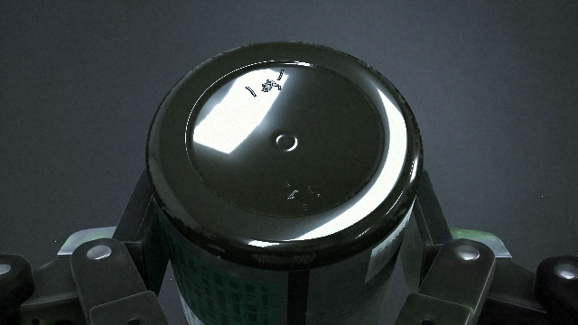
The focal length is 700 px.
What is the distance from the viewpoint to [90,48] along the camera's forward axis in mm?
354

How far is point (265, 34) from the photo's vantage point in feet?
1.178

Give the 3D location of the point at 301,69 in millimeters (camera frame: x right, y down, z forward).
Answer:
(3, -23, 169)

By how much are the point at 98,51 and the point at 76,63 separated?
1.3 cm

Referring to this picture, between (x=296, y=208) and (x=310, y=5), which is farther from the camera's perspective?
(x=310, y=5)

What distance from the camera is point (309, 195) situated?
0.149 metres

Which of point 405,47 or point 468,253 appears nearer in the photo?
point 468,253

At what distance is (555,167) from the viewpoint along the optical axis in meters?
0.309

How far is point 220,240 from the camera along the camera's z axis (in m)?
0.142

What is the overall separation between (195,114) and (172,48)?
203 mm

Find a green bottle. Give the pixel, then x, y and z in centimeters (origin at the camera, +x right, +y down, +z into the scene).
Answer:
(241, 165), at (-1.1, 0.1, 15.5)

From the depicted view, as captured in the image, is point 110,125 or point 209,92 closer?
point 209,92

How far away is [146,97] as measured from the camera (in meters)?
0.334

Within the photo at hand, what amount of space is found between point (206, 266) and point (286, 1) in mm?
248

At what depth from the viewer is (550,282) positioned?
133 mm

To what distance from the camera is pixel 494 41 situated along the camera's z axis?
35.5 cm

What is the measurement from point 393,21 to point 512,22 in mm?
62

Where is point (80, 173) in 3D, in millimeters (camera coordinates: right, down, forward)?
(-92, 5, 308)
